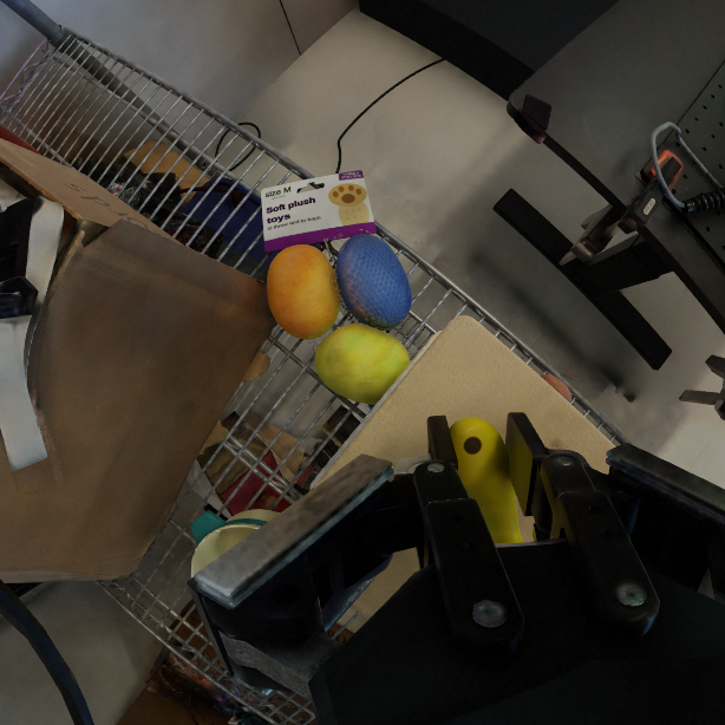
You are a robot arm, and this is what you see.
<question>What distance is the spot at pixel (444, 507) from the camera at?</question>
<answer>9.6 centimeters</answer>
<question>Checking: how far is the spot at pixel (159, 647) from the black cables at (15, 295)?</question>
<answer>127.5 centimeters</answer>
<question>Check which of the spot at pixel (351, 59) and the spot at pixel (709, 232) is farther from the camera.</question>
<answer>the spot at pixel (351, 59)</answer>
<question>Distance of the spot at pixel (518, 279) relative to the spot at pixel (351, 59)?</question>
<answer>79.2 centimeters</answer>
